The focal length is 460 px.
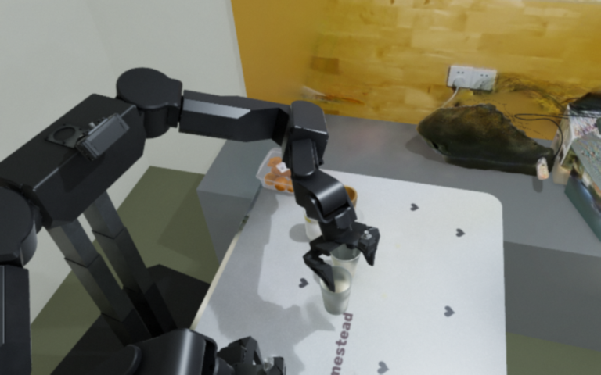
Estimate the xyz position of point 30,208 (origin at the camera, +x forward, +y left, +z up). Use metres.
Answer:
(0.767, 0.445, -0.034)

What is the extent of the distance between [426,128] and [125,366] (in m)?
1.338

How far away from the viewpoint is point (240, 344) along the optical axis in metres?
0.687

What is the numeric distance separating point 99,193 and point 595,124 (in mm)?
1520

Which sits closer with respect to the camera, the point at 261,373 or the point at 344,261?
the point at 261,373

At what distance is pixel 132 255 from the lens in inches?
48.95

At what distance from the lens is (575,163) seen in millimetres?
1524

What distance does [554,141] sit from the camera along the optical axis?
1725 millimetres

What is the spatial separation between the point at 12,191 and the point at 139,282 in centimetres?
59.4

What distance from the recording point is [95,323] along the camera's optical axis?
167.8cm

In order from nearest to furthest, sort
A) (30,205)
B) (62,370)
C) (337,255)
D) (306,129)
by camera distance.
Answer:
(30,205), (306,129), (337,255), (62,370)

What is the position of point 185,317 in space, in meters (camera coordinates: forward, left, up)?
(1.671, 0.415, -0.469)

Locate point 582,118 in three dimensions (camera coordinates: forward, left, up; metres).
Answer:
(1.560, -0.948, 0.233)

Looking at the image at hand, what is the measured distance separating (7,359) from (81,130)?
1.327ft

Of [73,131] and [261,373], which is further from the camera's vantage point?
[73,131]

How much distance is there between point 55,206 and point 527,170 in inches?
59.83

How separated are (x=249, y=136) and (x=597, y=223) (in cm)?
113.5

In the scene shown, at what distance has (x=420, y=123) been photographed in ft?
5.514

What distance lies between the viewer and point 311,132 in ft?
3.273

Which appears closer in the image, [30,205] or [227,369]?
[227,369]

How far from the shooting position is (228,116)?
103.4 cm

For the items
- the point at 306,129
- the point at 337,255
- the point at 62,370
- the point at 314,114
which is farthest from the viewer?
the point at 62,370

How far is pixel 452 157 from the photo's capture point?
1698 millimetres
